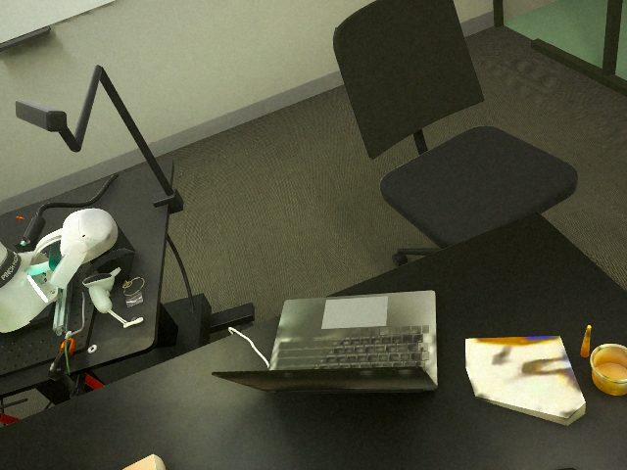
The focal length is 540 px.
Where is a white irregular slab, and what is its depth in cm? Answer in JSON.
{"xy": [550, 386], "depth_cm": 80.8}
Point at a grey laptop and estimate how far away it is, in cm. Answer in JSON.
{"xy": [384, 359], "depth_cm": 93.5}
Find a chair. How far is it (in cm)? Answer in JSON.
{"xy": [400, 78], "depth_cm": 171.7}
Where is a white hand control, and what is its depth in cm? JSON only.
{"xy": [95, 287], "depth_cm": 118.0}
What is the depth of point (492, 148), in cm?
175.1
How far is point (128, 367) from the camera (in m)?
1.83
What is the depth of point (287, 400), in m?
0.94
